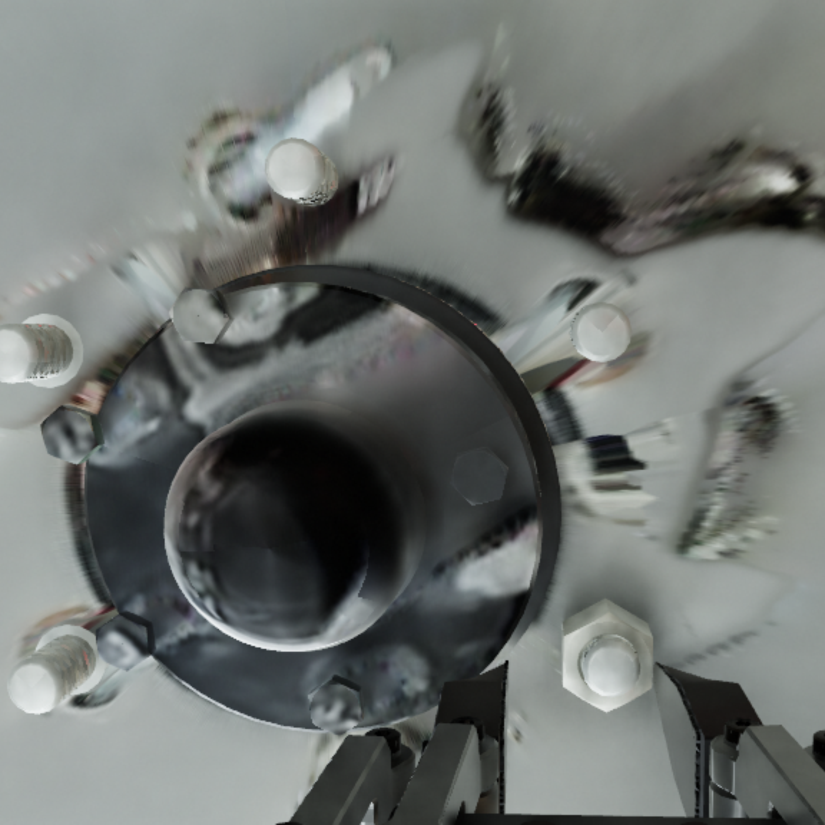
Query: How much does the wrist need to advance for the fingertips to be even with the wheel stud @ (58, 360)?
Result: About 0.9 centimeters
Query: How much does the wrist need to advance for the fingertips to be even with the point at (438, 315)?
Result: About 1.0 centimeters
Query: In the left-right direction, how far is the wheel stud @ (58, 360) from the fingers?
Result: 11.6 centimeters to the left
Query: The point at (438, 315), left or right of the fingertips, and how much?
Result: 3.1 centimeters to the left
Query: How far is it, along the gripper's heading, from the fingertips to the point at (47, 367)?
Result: About 0.6 centimeters
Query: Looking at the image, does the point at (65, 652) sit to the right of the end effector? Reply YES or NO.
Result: NO
